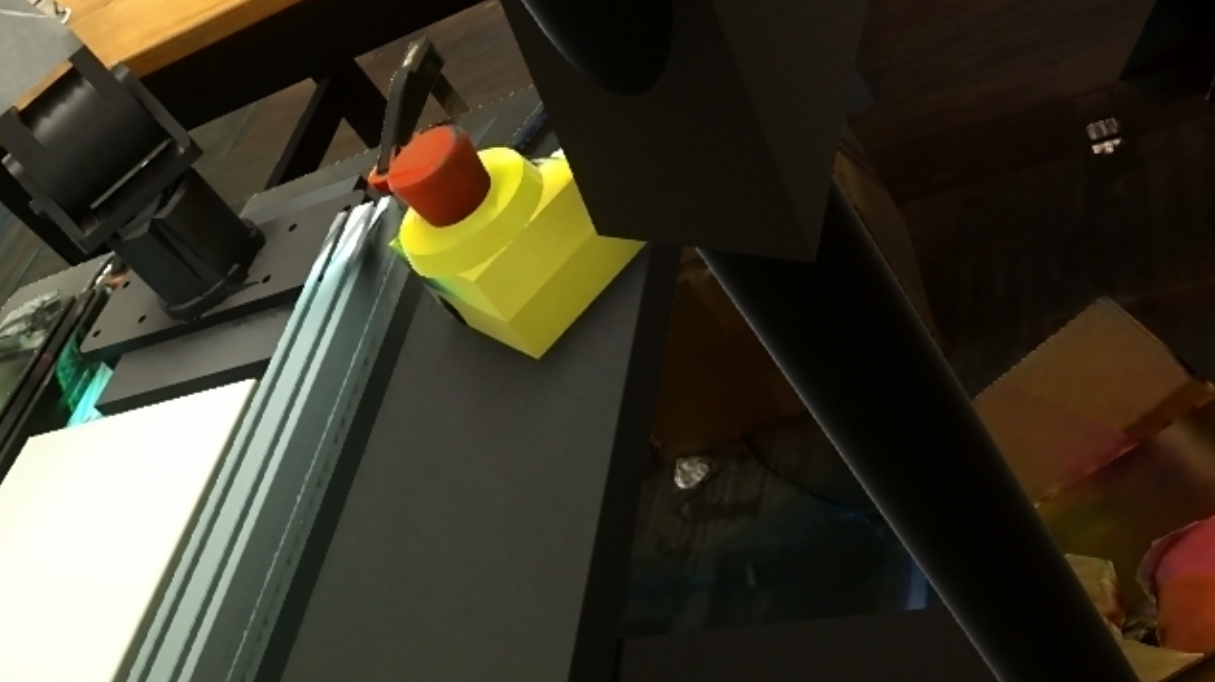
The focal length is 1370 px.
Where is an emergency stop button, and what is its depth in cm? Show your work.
Position in the image: (522, 250)
Edges: (412, 140), (582, 311)
Span in the image = √((582 − 412)² + (311 − 140)²) = 241 px
Real span ≈ 10.7 cm
Depth = focal length × real span / span in the image = 1370 × 10.7 / 241 = 60.8 cm
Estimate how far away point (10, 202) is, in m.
1.273
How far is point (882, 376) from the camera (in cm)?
31.1
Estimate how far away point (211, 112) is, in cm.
113.9
